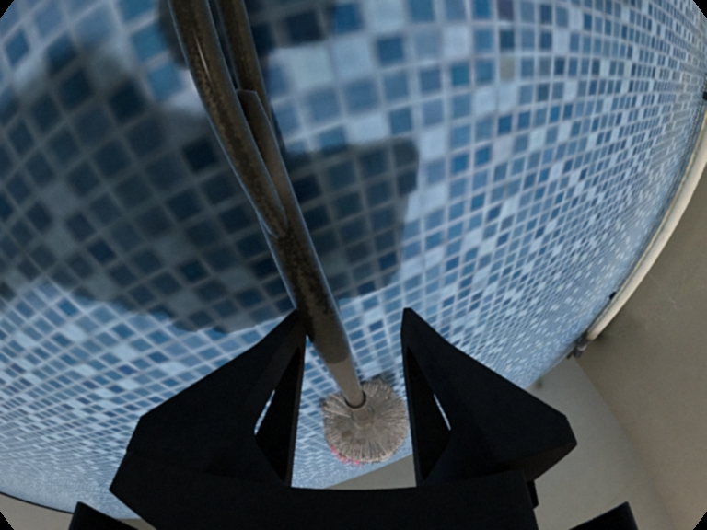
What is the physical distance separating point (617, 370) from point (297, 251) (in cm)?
114.7

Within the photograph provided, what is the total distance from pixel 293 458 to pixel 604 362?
1.15m

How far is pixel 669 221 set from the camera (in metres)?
0.31

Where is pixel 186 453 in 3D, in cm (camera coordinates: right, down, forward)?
(-2.7, 3.1, 3.6)

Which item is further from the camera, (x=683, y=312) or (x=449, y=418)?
(x=683, y=312)

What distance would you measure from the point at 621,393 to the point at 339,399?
1102mm

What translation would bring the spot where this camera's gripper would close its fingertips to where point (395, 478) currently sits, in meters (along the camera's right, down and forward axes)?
(0.138, 0.684, 0.682)

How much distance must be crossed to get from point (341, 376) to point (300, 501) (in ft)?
0.32

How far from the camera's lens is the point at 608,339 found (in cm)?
70.2

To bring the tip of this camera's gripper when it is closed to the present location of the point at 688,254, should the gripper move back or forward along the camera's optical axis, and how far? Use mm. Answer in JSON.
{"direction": "forward", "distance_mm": 250}

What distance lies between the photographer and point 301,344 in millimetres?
106

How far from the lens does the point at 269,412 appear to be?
0.294 ft

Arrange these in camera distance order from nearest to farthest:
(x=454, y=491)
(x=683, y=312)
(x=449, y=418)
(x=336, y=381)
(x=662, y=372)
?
1. (x=454, y=491)
2. (x=449, y=418)
3. (x=336, y=381)
4. (x=683, y=312)
5. (x=662, y=372)

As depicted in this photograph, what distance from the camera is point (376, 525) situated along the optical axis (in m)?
0.03

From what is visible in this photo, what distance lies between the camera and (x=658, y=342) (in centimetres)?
49.4

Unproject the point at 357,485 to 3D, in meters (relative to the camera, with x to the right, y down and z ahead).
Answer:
(0.014, 0.736, 0.802)

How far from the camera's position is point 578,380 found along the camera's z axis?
2.773ft

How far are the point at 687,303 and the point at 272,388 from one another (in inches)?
35.25

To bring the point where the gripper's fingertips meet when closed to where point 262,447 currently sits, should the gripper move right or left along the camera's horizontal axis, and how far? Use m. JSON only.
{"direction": "left", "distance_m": 0.030}

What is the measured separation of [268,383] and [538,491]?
43.82 inches

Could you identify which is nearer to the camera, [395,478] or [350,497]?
[350,497]

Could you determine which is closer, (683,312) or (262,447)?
(262,447)

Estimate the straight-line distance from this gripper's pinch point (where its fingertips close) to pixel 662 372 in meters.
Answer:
1.01

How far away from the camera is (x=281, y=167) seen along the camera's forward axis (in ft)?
0.20

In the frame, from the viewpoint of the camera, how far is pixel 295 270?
79 mm

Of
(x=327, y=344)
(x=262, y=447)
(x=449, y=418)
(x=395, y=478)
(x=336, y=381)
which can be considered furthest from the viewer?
(x=395, y=478)

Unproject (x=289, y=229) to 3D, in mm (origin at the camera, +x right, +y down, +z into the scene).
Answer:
(-15, -9, 70)
